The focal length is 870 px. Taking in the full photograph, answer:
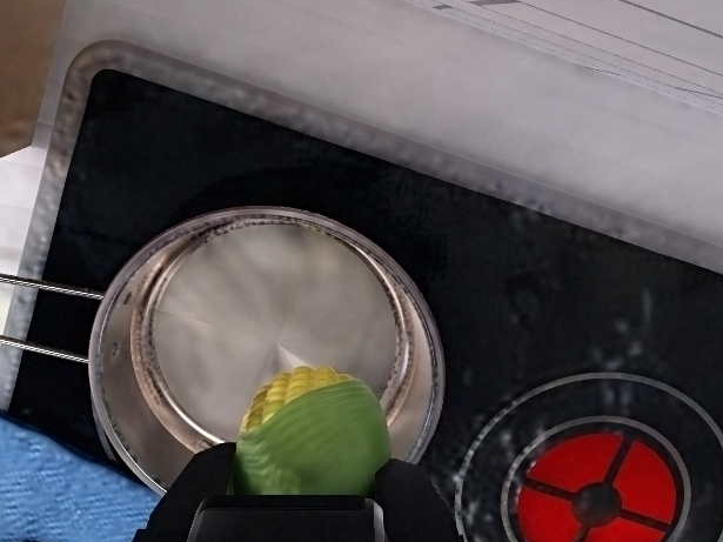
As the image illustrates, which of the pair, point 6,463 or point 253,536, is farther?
point 6,463

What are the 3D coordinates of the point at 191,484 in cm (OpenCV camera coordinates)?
(-3.4, 4.3, 17.5)

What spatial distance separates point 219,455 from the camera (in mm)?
188

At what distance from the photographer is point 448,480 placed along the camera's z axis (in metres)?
0.280

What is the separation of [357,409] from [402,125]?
0.094 metres

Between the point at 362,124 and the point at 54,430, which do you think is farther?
the point at 54,430

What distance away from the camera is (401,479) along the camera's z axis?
18.2 centimetres

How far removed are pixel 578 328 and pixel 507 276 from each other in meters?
0.028

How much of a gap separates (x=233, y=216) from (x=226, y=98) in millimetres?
41

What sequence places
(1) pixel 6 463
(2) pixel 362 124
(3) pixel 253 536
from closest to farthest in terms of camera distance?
(3) pixel 253 536, (2) pixel 362 124, (1) pixel 6 463

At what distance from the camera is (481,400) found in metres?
0.272

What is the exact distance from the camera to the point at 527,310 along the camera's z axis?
0.264m

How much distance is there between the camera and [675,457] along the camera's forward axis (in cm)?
27.8

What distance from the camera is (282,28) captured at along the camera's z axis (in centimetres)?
24.4

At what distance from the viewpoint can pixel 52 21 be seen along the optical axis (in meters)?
0.236

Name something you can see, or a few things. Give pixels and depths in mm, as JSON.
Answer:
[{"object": "metal pan", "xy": [253, 280], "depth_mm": 260}]

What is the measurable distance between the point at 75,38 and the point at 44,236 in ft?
0.192

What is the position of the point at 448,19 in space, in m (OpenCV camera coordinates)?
(0.025, -0.071, 0.243)
